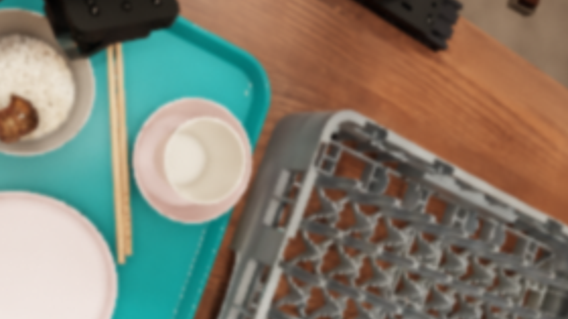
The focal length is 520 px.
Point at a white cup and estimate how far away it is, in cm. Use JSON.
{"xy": [205, 145], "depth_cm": 52.9}
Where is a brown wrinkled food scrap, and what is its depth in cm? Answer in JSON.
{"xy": [7, 120], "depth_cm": 45.4}
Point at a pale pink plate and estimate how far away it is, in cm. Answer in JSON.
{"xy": [43, 287], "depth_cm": 49.9}
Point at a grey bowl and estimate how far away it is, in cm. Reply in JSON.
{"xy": [15, 23], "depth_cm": 44.3}
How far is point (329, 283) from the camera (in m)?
0.586
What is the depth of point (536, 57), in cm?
174.6
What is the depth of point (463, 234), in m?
0.579
